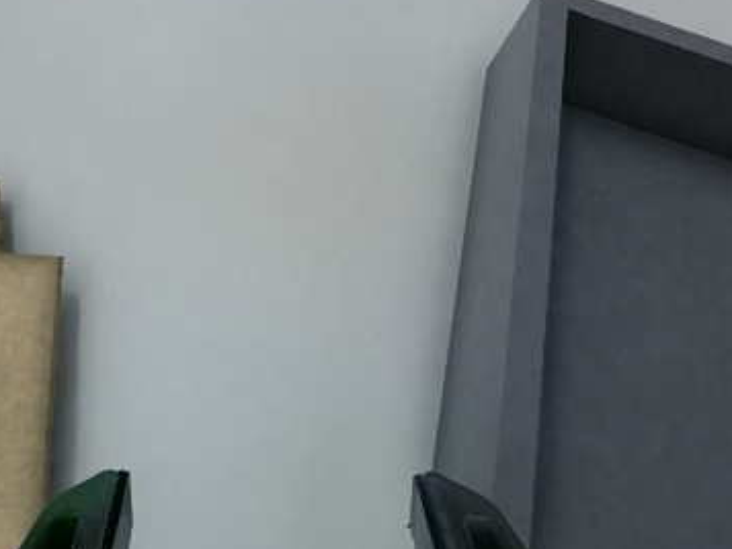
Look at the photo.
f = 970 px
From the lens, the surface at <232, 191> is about 25 centimeters away.
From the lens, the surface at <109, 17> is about 27 centimeters away.
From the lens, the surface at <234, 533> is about 21 centimeters away.
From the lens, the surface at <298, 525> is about 22 centimeters away.
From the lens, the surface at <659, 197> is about 29 centimeters away.
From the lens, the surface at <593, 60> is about 28 centimeters away.
